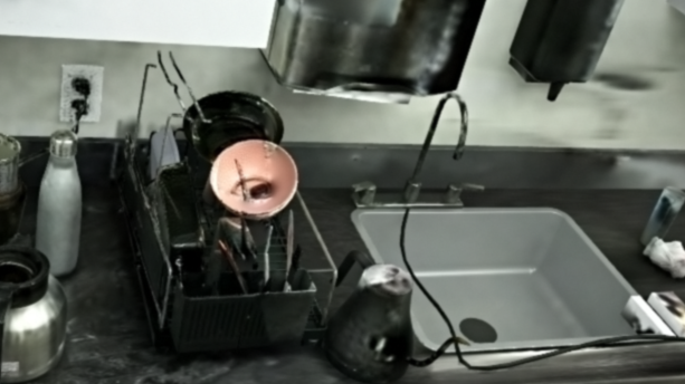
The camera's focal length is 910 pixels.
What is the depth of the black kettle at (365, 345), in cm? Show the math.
Real span ≈ 16.7 cm
Opposite edges: (340, 372), (411, 297)
Apparent span = √((411 - 340)² + (372 - 297)²) = 103 px
Distance = focal length × real span / apparent span = 910 × 16.7 / 103 = 147.5 cm
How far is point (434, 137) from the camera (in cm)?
194.7
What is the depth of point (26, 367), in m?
1.310
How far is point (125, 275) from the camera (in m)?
1.577
